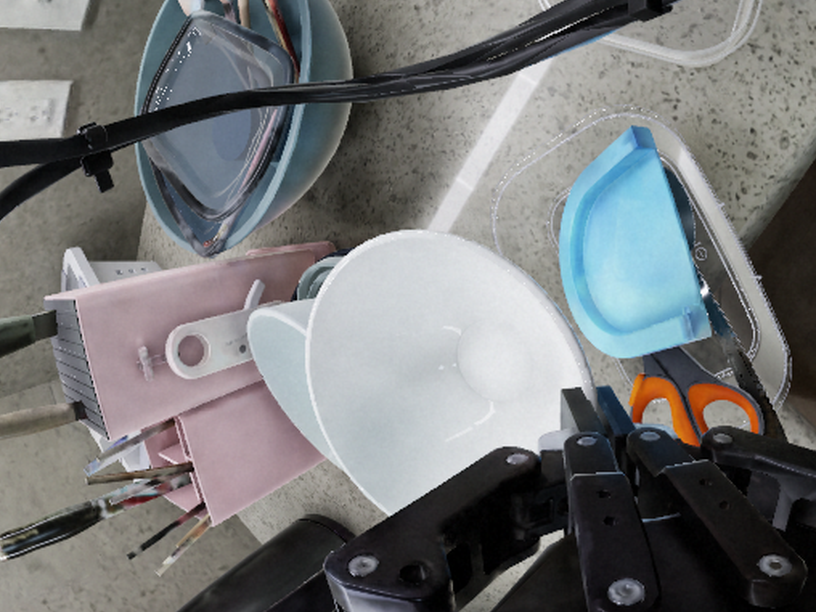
Is the dark green handled knife @ (20, 330) at a distance of less than 530 millimetres from the tips of the gripper fingers? Yes.
